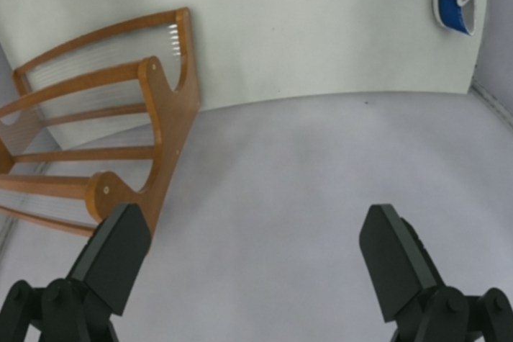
[INFO] TCP to the blue shoe near x=456, y=12 along tool axis (inches): 9
[INFO] the blue shoe near x=456, y=12 left/right from fingers (inches; use signs: + is right): +12
[INFO] the brown wooden shoe shelf near x=111, y=74 left-right relation to gripper: left
